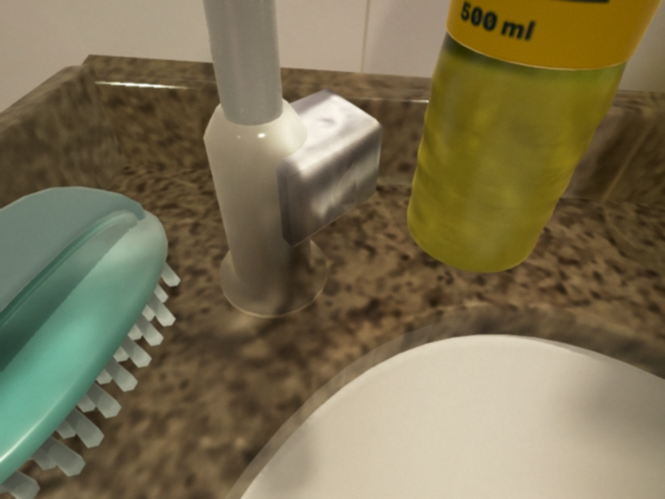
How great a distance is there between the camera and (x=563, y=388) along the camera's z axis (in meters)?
0.203

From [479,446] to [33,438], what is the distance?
0.658 ft

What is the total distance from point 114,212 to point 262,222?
5.4cm

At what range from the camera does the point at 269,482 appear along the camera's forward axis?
15.7 centimetres

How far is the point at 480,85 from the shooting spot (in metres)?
0.129

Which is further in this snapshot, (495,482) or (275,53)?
(495,482)

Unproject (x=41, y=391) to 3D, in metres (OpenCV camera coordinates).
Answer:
(-0.081, 0.040, 0.114)

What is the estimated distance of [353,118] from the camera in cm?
14.5

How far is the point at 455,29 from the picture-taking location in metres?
0.130

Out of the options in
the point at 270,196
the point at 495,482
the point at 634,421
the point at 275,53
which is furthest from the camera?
the point at 495,482

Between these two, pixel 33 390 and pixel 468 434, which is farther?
pixel 468 434

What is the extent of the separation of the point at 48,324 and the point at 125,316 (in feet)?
0.074

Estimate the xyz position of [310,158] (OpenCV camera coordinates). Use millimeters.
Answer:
(-7, -29, 129)

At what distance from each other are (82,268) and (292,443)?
0.336 ft

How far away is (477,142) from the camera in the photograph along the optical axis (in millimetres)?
140

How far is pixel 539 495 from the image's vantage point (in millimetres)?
217

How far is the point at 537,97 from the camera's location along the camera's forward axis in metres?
0.123
